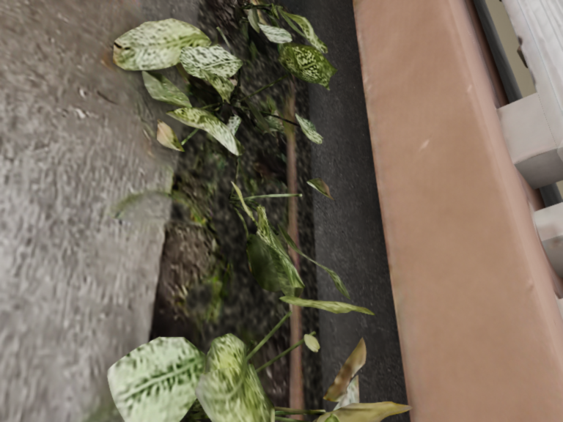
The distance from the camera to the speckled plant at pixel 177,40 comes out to 591 millimeters.
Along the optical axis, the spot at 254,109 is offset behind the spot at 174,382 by 286 millimeters.
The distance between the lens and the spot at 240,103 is 684 millimeters.
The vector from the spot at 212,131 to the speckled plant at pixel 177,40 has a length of 177 millimeters.
